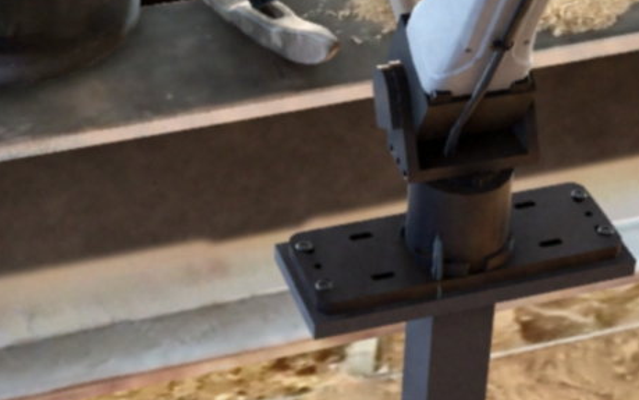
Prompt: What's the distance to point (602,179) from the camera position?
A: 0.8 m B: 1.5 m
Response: B

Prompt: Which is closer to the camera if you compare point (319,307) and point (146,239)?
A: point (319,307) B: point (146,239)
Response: A

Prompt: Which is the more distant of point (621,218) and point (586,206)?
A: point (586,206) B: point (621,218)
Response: B

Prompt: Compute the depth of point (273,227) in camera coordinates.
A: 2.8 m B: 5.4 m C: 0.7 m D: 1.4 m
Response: D

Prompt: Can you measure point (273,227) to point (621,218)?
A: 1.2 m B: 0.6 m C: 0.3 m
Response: C

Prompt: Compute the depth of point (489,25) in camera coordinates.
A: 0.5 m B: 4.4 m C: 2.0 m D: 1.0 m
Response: D

